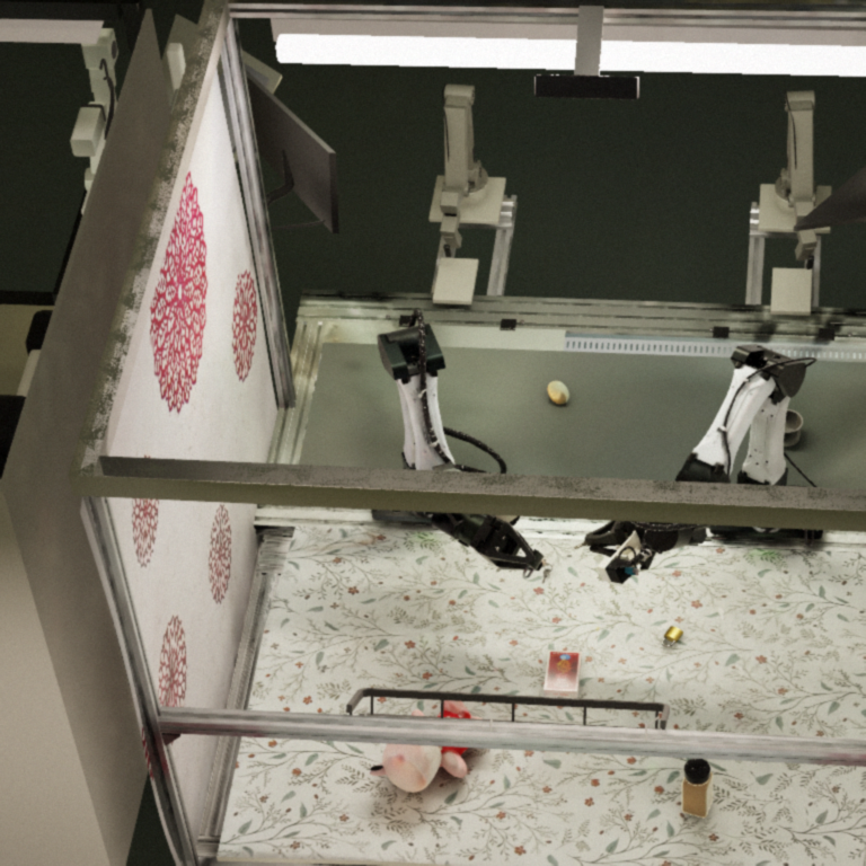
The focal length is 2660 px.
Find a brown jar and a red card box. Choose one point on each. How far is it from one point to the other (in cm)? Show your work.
Brown jar: at (697, 803), depth ≈ 431.9 cm
Red card box: at (566, 673), depth ≈ 454.4 cm
Difference in the image plane ≈ 27.6 cm
Depth difference = 454.4 - 431.9 = 22.5 cm
Straight-line distance = √(difference in the image plane² + depth difference²) = √(27.6² + 22.5²) = 35.6 cm
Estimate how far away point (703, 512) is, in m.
3.532
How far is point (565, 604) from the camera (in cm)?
467.2
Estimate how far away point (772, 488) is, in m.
3.537
